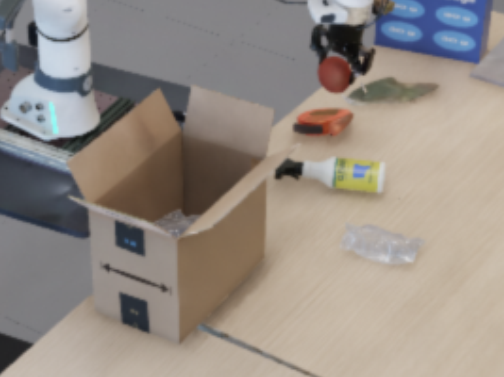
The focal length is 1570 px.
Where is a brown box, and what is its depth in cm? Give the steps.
Location: (210, 151)
Opposite edges: (129, 325), (203, 88)
Size in pixels = sqrt((203 - 129)**2 + (325 - 88)**2) = 248 px
Real size ~ 51.7 cm
Distance from the camera = focal length * real size / size in pixels = 1570 * 51.7 / 248 = 327.3 cm
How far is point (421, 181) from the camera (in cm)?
360.5
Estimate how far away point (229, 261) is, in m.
3.226
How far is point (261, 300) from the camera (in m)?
3.263
